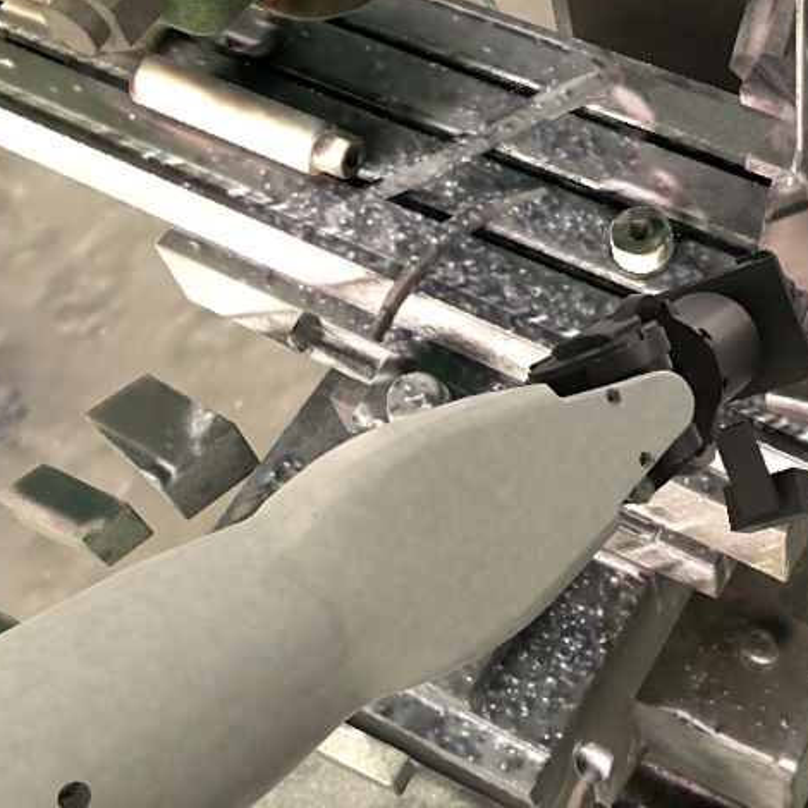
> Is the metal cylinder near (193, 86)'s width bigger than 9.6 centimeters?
No.
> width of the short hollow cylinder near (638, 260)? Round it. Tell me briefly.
To grasp the short hollow cylinder near (638, 260), the gripper must open about 4 centimeters.
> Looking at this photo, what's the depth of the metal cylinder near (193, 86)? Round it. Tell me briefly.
The z-distance from the camera to the metal cylinder near (193, 86) is 104 centimeters.
